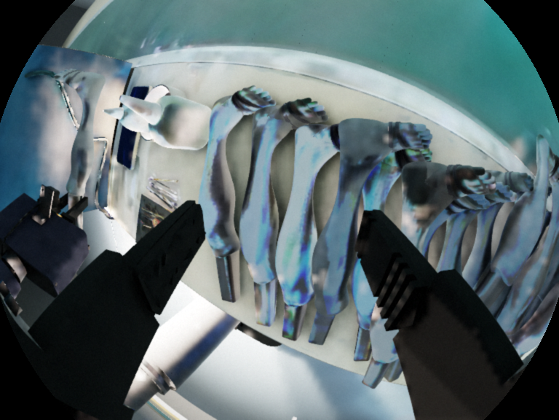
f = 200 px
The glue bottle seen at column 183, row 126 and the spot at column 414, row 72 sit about 0.25 m from each other.
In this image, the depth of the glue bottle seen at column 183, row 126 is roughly 0.18 m.
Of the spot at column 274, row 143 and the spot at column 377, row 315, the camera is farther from the spot at column 274, row 143.
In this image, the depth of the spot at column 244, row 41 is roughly 0.20 m.
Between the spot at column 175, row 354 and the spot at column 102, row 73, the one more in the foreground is the spot at column 102, row 73.
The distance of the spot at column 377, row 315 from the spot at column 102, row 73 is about 0.54 m.
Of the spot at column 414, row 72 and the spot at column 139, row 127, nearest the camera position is the spot at column 414, row 72.
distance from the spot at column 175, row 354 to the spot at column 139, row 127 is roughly 0.50 m
